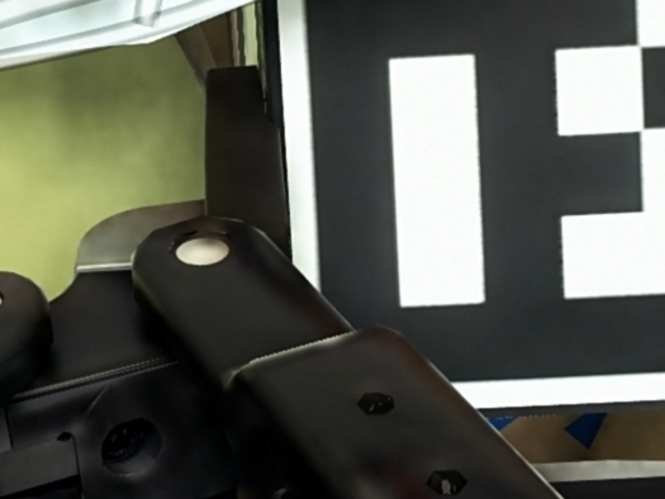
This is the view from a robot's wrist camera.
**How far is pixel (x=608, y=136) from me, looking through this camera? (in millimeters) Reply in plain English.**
I'd estimate 149 millimetres.

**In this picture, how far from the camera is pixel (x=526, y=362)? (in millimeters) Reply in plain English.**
Maybe 152 millimetres.

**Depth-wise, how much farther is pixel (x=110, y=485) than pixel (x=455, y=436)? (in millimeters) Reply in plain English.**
That's about 29 millimetres.

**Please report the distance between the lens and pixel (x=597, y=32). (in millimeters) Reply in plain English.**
Its depth is about 148 millimetres.

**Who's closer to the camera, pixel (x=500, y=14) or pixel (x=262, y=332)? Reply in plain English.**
Pixel (x=262, y=332) is the nearer one.

